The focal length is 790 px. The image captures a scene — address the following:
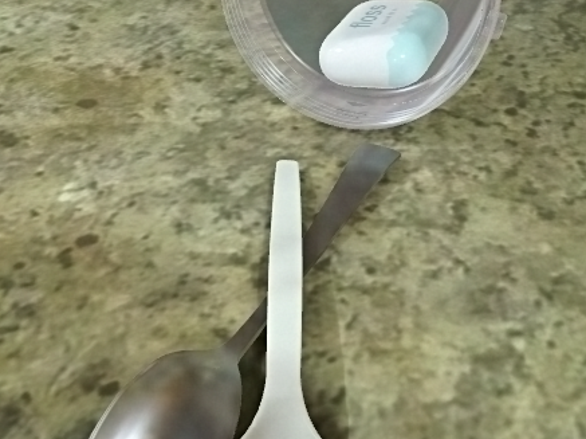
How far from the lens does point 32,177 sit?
285 millimetres

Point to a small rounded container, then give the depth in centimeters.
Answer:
(394,46), 30.0 centimeters

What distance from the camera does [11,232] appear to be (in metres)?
0.261

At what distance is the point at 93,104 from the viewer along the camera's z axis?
32.5 cm

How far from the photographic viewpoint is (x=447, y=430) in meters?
0.199

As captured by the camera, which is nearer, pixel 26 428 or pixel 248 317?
pixel 26 428

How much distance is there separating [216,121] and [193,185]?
0.043 meters

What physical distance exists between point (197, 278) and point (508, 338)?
0.308 feet

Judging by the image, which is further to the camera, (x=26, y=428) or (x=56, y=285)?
(x=56, y=285)

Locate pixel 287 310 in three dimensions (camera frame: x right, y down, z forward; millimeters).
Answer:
(-1, 25, 218)

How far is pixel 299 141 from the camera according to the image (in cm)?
30.3

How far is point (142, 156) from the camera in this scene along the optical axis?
295 mm

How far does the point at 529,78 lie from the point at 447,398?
18.3cm

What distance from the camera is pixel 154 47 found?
0.364 meters

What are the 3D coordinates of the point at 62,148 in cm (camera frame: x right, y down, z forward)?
(-8.7, -2.7, 30.0)

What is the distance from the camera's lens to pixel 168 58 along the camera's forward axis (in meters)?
0.356

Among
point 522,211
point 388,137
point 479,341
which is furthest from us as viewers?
point 388,137

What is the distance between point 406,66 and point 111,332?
0.151 meters
